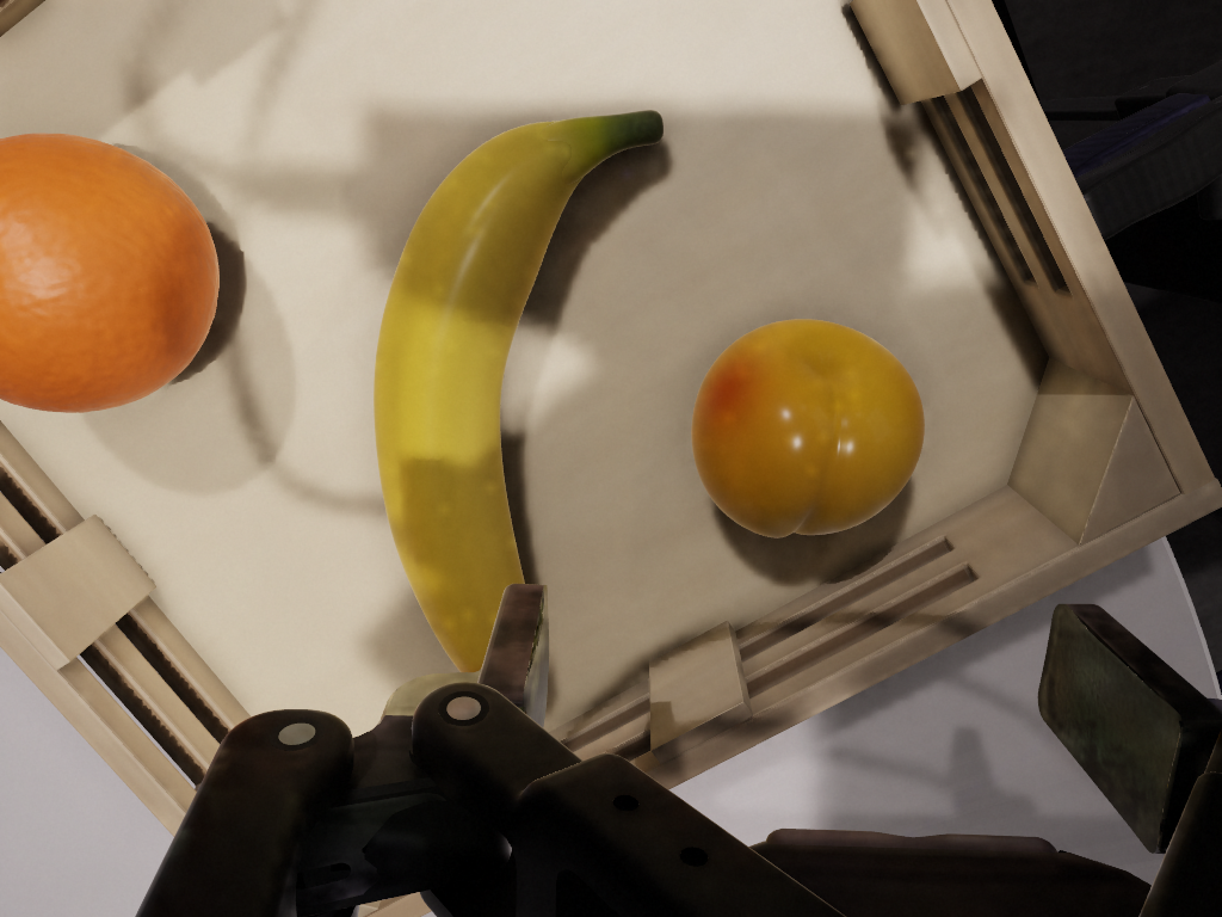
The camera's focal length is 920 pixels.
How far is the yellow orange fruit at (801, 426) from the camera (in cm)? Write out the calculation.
Physical span: about 5.9 cm
Opposite edges: (691, 436), (924, 417)
Span in pixels = sqrt((924 - 691)^2 + (436 - 417)^2) = 234 px
Depth = focal length * physical span / span in pixels = 920 * 5.9 / 234 = 23.2 cm
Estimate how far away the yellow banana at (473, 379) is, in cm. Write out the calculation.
Physical span: about 13.4 cm
Opposite edges: (410, 586), (554, 120)
Span in pixels = sqrt((554 - 410)^2 + (586 - 120)^2) = 488 px
Depth = focal length * physical span / span in pixels = 920 * 13.4 / 488 = 25.3 cm
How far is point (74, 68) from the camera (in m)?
0.255
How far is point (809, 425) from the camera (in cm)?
22.1
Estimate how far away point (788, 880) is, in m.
0.079
